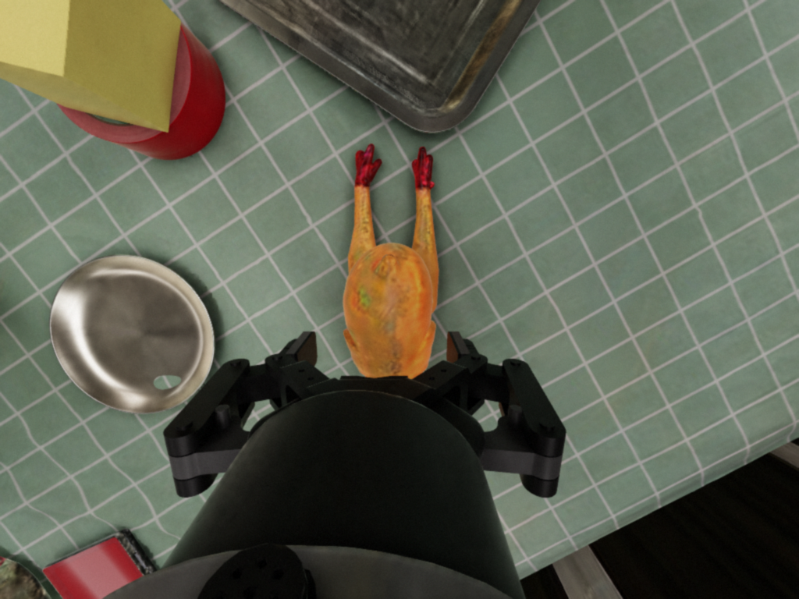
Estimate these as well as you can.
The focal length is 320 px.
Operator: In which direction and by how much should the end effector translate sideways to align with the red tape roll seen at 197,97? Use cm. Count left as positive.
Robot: 13.1
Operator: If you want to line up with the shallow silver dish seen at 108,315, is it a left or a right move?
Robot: left
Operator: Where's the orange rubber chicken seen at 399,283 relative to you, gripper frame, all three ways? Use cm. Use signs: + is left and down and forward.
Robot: -1.2, -3.9, 0.6
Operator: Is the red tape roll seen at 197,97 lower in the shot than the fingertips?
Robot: no
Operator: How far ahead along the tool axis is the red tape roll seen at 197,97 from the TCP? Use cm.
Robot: 5.4
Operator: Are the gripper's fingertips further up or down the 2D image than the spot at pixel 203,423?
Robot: up
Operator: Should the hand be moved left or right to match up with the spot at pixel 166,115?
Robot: left
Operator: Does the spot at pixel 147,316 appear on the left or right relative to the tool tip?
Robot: left
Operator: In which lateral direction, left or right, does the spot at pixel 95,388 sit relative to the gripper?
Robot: left
